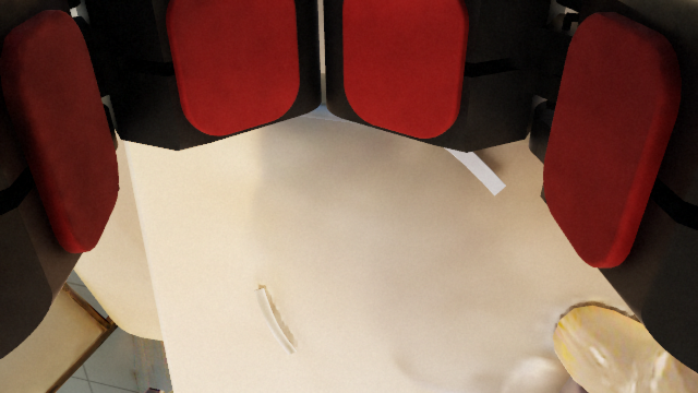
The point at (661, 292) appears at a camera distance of 6.6 centimetres.
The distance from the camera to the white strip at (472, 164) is 15.1 centimetres.
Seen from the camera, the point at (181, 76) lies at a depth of 10.7 centimetres.
